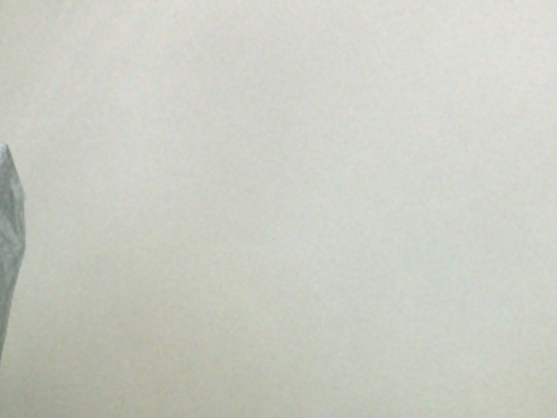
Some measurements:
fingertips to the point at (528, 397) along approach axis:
2.2 inches.
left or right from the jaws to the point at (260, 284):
Left.
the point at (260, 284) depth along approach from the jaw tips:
5.3 inches.
